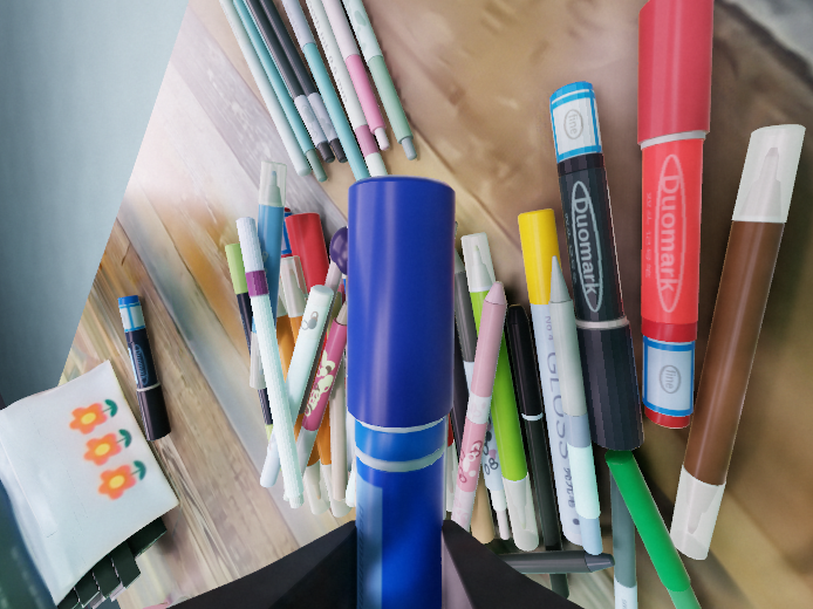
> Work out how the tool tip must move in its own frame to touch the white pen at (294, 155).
7 cm to the left, 14 cm up and 12 cm forward
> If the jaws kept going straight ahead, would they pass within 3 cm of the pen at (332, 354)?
no
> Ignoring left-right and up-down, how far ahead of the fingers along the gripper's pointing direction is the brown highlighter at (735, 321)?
4 cm
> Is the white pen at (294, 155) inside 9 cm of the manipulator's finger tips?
no
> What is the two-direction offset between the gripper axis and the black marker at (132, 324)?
28 cm to the left and 3 cm up
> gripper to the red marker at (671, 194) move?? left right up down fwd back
9 cm to the right, 9 cm up and 3 cm forward
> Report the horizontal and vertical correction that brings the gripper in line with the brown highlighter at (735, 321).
11 cm to the right and 5 cm up
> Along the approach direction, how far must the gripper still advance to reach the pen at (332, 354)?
10 cm
